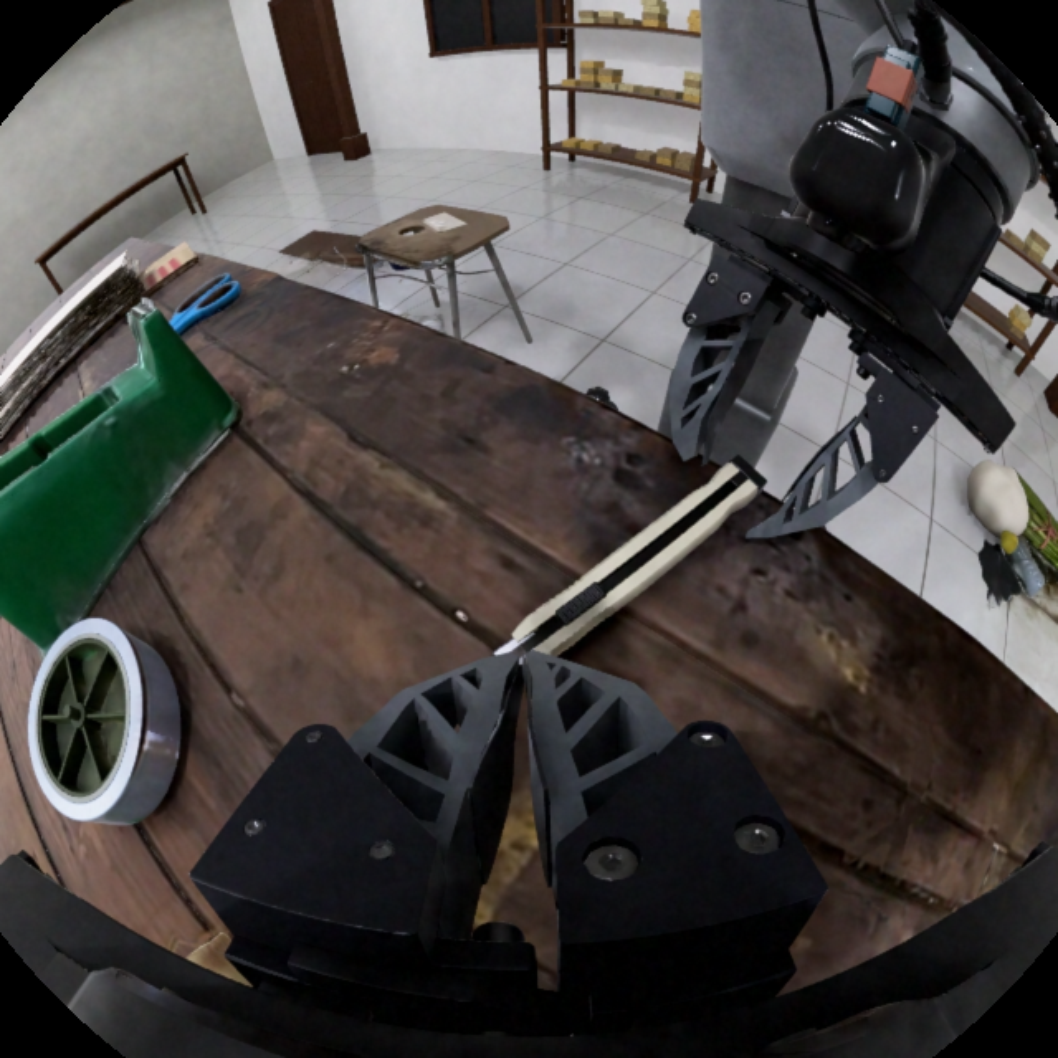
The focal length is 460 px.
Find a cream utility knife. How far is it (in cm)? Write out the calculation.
Position in the image: (733, 496)
Opposite edges: (616, 549), (646, 588)
Span in the image = √((646 - 616)² + (588 - 549)²) = 49 px
Actual span ≈ 1.9 cm
Distance = focal length × actual span / span in the image = 460 × 1.9 / 49 = 17.8 cm
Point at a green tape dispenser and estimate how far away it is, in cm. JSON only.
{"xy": [65, 559], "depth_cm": 15.8}
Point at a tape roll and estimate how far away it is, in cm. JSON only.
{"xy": [106, 771], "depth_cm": 11.7}
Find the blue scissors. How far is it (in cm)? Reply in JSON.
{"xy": [194, 306], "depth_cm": 31.8}
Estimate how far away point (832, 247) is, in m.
0.098
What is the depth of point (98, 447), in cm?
16.1
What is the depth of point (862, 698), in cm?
14.8
